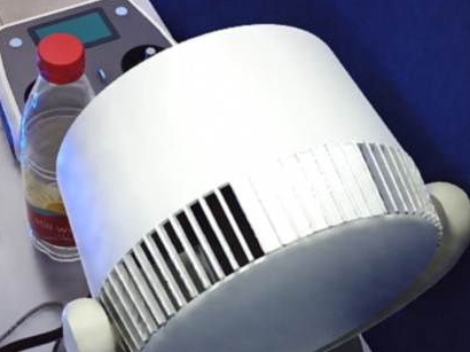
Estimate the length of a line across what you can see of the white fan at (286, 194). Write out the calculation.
Real size ≈ 24.2 cm
Edges: (60, 194), (466, 194)
Apparent size = 466 − 60 = 406 px
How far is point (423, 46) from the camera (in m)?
0.526
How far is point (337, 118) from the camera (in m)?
0.466
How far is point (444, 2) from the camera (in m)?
0.496
